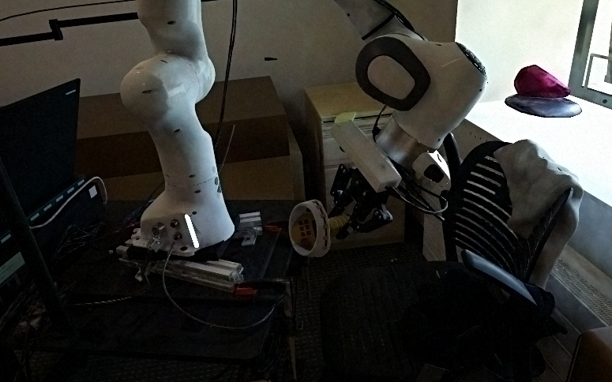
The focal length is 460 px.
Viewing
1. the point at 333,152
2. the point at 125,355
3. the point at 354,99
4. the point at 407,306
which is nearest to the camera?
the point at 125,355

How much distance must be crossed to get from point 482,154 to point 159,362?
1327 millimetres

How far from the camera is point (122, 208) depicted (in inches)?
52.58

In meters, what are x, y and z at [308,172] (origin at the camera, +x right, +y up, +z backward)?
(0.013, 0.110, -2.774)

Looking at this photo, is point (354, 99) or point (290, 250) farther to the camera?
point (354, 99)

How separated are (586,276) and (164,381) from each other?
1346mm

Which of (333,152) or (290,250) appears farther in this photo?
(333,152)

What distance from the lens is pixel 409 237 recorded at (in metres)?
2.35

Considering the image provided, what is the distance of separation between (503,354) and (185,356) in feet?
2.42

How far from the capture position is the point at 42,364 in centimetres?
171.1

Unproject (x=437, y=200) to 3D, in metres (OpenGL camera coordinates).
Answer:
(0.498, -0.036, -1.780)

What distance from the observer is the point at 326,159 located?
2072 mm

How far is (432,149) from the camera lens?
0.70 metres

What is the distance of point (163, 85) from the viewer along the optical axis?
0.77m

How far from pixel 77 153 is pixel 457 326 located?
146.0 centimetres

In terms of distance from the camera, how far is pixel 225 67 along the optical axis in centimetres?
244.9

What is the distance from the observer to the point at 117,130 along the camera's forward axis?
1776 mm
